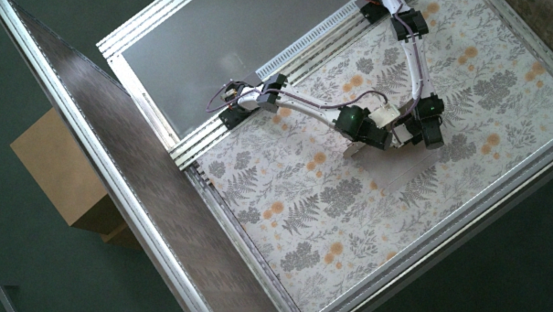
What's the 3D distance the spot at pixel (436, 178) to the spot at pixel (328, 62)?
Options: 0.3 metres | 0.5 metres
0.5 metres
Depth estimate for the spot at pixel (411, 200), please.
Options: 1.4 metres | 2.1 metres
2.1 metres
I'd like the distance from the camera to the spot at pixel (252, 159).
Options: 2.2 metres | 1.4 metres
2.2 metres
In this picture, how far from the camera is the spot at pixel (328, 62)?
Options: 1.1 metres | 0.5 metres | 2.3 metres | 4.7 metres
2.3 metres
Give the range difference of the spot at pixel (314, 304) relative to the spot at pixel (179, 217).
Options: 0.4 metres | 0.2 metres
0.4 metres
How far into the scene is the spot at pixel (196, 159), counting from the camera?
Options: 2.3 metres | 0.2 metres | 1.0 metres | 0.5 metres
2.3 metres
